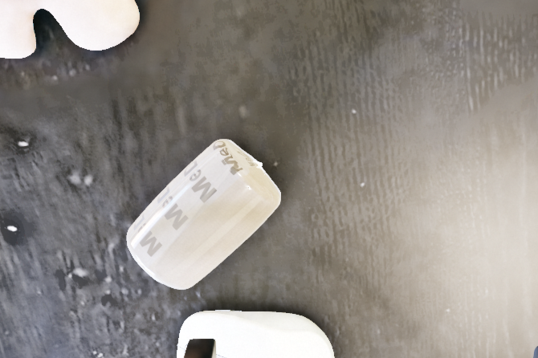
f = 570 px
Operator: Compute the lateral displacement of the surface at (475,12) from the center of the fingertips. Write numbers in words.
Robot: Right by eighty-four millimetres
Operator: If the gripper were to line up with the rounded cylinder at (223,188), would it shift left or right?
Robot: Left
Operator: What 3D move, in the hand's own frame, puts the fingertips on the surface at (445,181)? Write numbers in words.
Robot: Right by seventy-six millimetres, up by twenty-four millimetres, forward by one hundred seventy-three millimetres
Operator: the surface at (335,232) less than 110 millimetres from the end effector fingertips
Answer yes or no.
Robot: No
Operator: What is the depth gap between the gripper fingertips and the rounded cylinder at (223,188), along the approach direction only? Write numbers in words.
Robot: One hundred thirty-three millimetres
